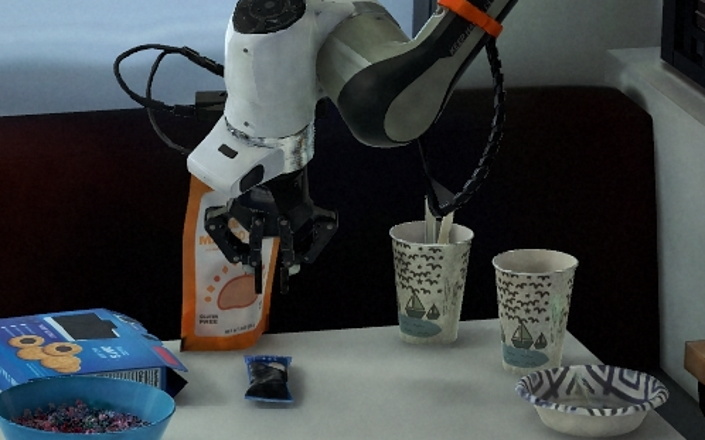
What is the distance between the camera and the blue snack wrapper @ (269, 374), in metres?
4.37m
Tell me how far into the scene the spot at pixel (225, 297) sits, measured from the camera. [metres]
4.47m
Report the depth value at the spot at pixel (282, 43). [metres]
4.12m
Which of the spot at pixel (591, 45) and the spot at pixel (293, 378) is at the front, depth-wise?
the spot at pixel (293, 378)
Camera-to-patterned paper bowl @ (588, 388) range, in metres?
4.34m
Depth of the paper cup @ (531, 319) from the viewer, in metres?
4.41m
